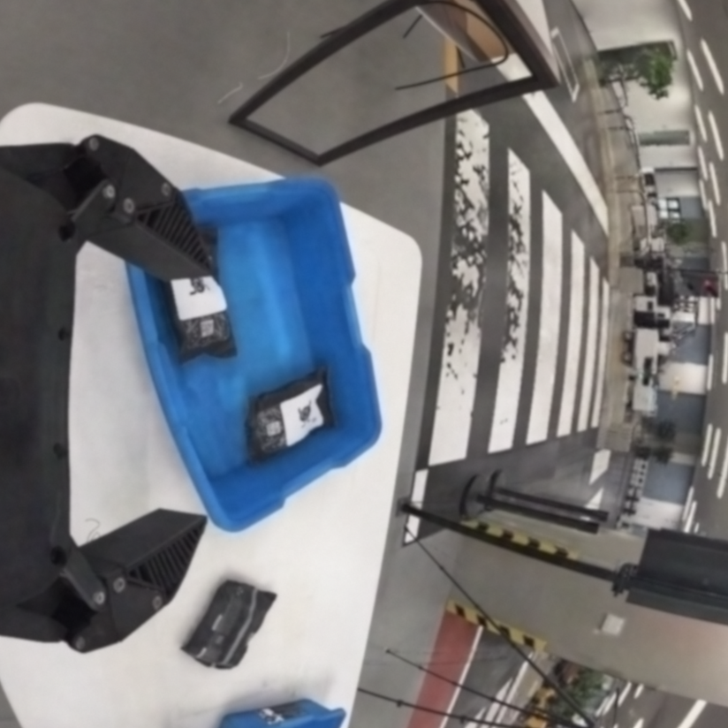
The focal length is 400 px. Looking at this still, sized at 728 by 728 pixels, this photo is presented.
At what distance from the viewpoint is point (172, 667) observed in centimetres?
36.6

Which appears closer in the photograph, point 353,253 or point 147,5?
point 353,253

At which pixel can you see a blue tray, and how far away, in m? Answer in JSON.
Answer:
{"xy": [298, 717], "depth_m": 0.440}

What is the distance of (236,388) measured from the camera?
42.5cm

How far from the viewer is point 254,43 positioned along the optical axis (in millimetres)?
1117

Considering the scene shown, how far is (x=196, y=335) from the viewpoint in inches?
13.59

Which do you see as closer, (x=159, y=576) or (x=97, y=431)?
(x=159, y=576)

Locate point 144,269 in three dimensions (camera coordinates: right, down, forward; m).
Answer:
(-0.091, -0.041, 0.145)

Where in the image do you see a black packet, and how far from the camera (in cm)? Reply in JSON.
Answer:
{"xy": [275, 428], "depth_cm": 42.1}

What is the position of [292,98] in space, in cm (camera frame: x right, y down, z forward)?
(-25.5, -102.2, 127.3)

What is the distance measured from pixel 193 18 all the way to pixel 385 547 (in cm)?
245.3

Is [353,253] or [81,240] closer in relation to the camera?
[81,240]

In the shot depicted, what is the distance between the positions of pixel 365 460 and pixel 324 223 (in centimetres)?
34.9

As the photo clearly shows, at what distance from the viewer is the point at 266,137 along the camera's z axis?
1.19m

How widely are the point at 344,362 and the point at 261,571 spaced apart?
29.8 centimetres

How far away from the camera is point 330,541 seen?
551 millimetres

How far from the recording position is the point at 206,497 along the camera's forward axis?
32.5 centimetres

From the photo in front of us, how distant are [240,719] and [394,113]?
219.7 cm

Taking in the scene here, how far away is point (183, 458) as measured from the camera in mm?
315
